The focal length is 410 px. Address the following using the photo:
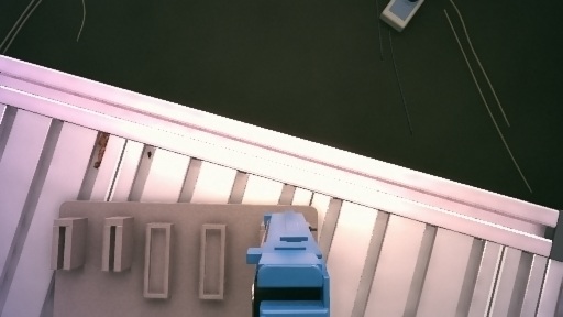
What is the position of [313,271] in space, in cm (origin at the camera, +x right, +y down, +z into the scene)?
(0.8, 2.9, 10.5)

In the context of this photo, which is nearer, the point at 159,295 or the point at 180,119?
the point at 159,295

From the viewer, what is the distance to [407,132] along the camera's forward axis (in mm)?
1150

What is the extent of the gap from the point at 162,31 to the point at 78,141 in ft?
3.009

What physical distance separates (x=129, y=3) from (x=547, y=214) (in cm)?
117.2

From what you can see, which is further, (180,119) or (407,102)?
(407,102)

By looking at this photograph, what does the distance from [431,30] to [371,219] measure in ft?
3.259

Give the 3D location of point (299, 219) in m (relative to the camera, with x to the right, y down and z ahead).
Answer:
(0.010, 0.034, 0.227)

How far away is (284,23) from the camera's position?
1.170 metres

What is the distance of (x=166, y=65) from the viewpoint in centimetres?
116.5

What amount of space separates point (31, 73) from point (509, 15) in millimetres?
1235

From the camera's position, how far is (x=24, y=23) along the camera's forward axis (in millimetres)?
1175

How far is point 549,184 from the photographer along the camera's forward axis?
3.737 feet

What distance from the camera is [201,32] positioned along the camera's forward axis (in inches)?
46.06

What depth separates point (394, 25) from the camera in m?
1.150

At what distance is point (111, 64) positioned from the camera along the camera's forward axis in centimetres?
116.6

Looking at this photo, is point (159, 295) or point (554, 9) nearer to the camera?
point (159, 295)

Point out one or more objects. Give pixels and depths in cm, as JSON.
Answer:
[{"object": "disk", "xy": [279, 283], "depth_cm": 10.5}, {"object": "white blue box", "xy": [392, 12], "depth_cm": 113.3}]
